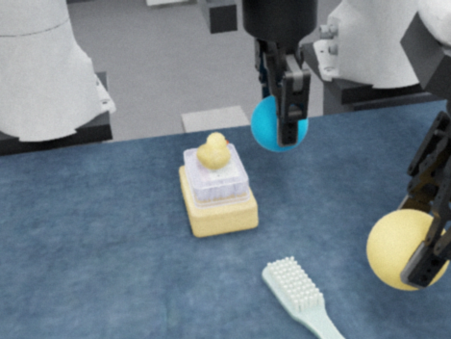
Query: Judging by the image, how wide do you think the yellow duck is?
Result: From the image, the width of the yellow duck is estimated at 1.5 inches.
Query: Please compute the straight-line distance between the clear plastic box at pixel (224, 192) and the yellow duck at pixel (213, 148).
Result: The Euclidean distance from the clear plastic box at pixel (224, 192) to the yellow duck at pixel (213, 148) measures 1.9 inches.
